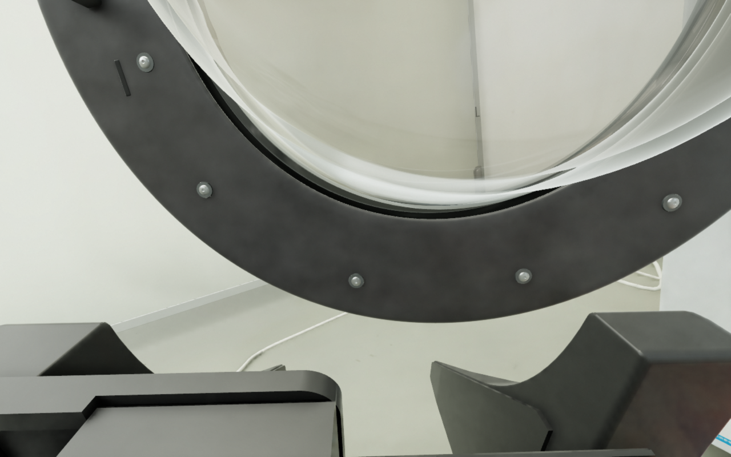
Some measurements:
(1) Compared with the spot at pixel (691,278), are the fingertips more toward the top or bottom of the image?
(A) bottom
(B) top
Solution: (A)
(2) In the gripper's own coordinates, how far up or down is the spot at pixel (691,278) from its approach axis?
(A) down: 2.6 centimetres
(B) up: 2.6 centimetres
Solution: (A)
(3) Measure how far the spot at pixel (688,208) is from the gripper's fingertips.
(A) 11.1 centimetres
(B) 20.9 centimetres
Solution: (B)
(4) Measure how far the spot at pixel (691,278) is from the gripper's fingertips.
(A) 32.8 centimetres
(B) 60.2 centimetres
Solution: (A)
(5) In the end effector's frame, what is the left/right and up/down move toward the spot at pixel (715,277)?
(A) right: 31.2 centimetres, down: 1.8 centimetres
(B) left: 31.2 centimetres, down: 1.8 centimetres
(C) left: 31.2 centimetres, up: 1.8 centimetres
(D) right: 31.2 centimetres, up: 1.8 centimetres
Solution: (A)
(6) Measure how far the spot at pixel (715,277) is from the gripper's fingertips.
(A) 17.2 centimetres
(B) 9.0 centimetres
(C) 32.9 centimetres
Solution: (C)
